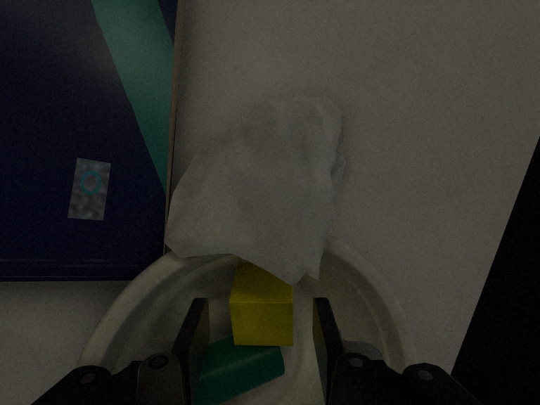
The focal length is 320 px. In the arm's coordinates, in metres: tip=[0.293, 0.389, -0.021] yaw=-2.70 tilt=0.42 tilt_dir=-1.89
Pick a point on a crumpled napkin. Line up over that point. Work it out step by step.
Crumpled napkin: at (297, 164)
Going straight down, the gripper lands at: (258, 312)
Error right in the image: about 0.011 m
Error up in the image: about 0.067 m
Image right, in the arm's axes = (cos(yaw), sin(yaw)) = (cos(-2.70), sin(-2.70)) = (-0.904, -0.427)
Image up, in the arm's axes = (-sin(yaw), cos(yaw)) = (0.427, -0.904)
Move = error right * image right + error up * image up = 0.011 * (-0.904, -0.427) + 0.067 * (0.427, -0.904) = (0.019, -0.065) m
Target = tip + move = (0.293, 0.389) + (0.019, -0.065) = (0.312, 0.324) m
Distance to move = sqrt(0.019^2 + (-0.065)^2) = 0.068 m
Lined up before moving (within 0.02 m)? 0.068 >= 0.02, so no
